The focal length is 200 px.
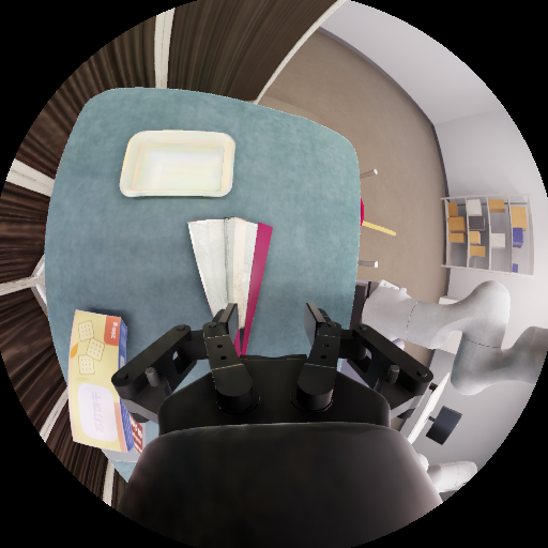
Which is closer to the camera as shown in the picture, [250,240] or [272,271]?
[250,240]

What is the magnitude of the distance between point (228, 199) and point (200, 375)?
0.337 m

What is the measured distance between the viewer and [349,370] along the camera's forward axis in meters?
0.649

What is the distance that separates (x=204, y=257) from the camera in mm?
308

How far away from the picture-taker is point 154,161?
0.838 feet

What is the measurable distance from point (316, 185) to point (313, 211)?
6.2 centimetres

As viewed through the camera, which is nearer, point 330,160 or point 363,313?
point 330,160

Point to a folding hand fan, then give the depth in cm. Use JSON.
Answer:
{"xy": [244, 248], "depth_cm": 32.2}

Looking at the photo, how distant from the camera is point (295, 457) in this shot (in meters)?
0.018

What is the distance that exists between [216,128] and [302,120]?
0.697ft

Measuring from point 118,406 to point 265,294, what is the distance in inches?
12.64

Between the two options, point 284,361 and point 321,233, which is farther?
point 321,233

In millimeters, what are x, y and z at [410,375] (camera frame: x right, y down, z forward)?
(56, 42, 60)

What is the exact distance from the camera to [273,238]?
1.208 feet

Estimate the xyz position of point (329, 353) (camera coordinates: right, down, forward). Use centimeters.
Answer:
(2.3, 3.3, 7.5)

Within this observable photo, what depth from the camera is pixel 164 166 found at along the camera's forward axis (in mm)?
265

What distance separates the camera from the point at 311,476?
0.59 inches

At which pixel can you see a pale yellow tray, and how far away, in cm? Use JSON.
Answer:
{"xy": [208, 168], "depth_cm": 29.9}

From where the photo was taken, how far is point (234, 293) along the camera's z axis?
31.5cm
